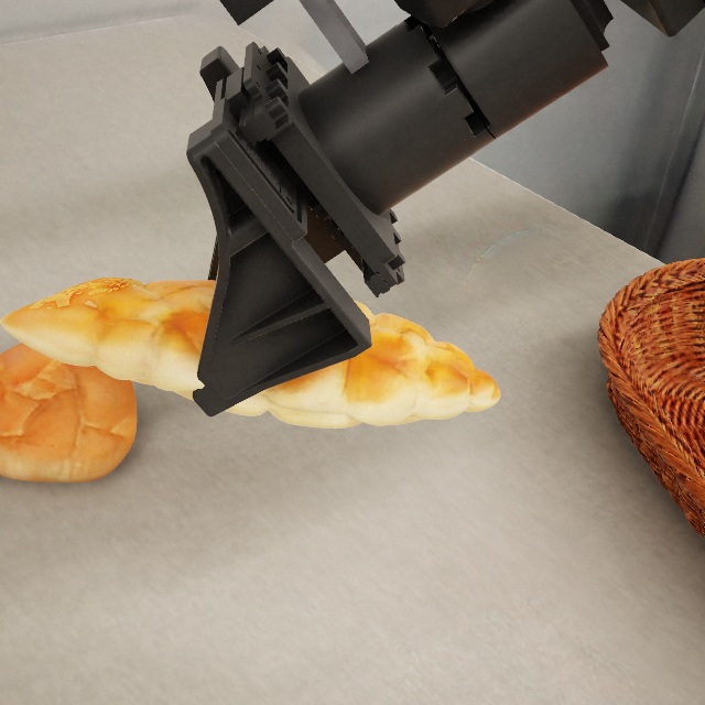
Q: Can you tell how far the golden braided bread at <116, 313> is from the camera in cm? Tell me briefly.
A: Approximately 52.7 centimetres.
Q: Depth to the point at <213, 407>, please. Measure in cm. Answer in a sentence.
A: The point at <213, 407> sits about 52.5 centimetres away.
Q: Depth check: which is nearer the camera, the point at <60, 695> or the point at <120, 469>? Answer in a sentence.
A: The point at <60, 695> is closest.
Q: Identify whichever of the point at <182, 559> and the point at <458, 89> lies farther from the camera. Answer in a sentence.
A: The point at <182, 559> is deeper.
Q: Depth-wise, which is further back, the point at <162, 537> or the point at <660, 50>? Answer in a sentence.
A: The more distant is the point at <660, 50>.
